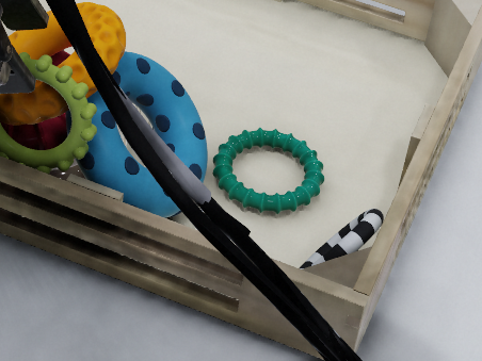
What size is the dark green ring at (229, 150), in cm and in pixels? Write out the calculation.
True size ≈ 6.2 cm
Opposite edges: (215, 167), (322, 174)
Size in pixels = √((322 - 215)² + (174 - 167)²) = 107 px
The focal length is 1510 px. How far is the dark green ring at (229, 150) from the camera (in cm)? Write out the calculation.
Distance = focal length × true size / size in pixels = 1510 × 6.2 / 107 = 87.5 cm
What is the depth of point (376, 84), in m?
0.940
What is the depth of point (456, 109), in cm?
89.1
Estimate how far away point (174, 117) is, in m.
0.847
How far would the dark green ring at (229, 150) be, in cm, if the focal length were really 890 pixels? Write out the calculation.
Distance = focal length × true size / size in pixels = 890 × 6.2 / 107 = 51.6 cm
